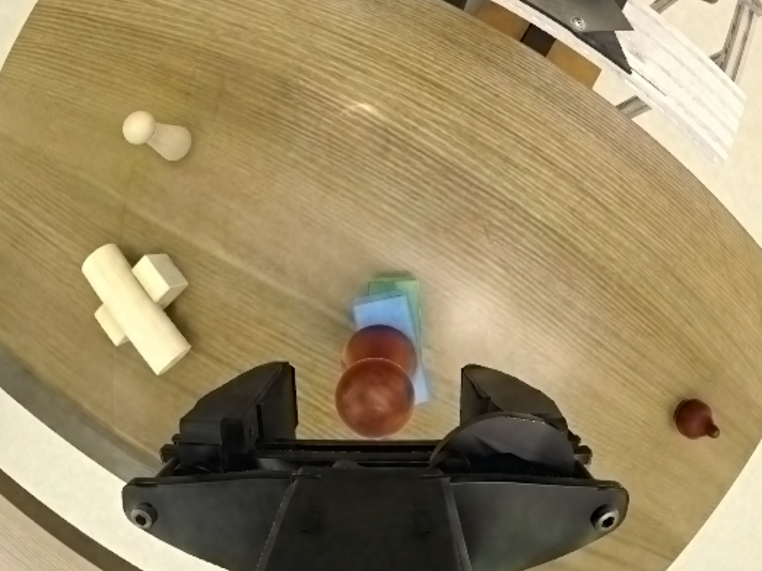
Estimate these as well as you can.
- shift to point the gripper at the plain cylinder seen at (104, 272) (mm; count left and down as positive): +174, -41
- the plain block seen at (167, 279) L/R of the fingertips: left
- end effector tip to the blue block seen at (380, 308) distance (mm): 92
- fingertip-to-plain pawn seen at (136, 127) distance (mm): 207
- pixel (124, 56) lateral displacement relative to the gripper (mm; positive means left): +195
